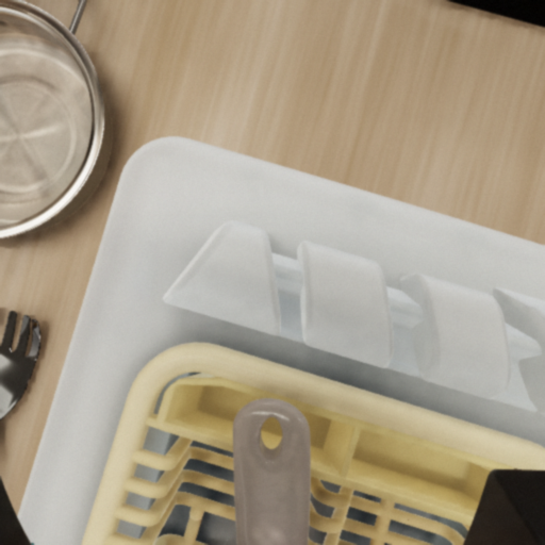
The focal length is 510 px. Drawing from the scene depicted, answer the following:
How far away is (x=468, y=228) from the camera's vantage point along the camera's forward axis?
15.3 centimetres

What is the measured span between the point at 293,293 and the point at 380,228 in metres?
0.032

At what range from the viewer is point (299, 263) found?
0.482 ft

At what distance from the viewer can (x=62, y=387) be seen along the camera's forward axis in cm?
15.4

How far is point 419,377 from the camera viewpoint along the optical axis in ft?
0.498

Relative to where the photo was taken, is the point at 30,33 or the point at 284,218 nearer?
the point at 284,218

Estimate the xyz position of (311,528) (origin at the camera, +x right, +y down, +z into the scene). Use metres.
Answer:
(0.016, 0.103, 0.206)

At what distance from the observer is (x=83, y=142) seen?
23.8 cm

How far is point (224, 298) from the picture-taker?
0.453 feet

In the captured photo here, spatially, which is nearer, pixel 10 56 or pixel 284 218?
pixel 284 218

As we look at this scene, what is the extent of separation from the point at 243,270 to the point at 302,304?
0.022 metres

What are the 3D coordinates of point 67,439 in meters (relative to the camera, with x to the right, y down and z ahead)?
(-0.061, 0.050, 0.153)

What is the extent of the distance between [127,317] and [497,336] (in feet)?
0.340

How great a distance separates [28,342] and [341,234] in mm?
161

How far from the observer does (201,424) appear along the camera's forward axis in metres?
0.162

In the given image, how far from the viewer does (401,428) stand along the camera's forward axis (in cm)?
14.5

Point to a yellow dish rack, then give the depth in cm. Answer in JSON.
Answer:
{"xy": [436, 462], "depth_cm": 18.4}
